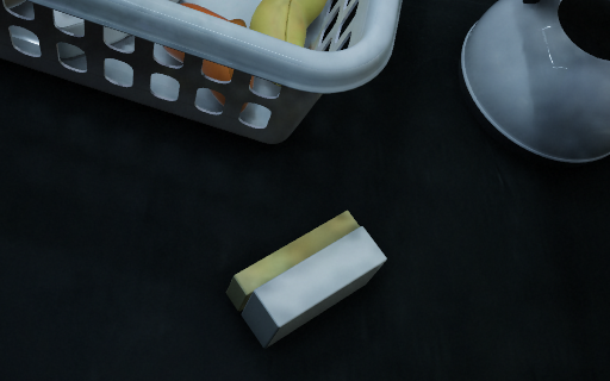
In this image, the depth of the spot at pixel 325,180 is roughly 0.464 m.
In this image, the depth of the spot at pixel 265,374 is roughly 0.402 m.
In this image, the depth of the spot at pixel 479,162 is roughly 0.499 m.
In this image, the depth of the spot at pixel 297,13 is roughly 0.465 m.
In this image, the depth of the spot at pixel 285,288 is roughly 0.386 m.
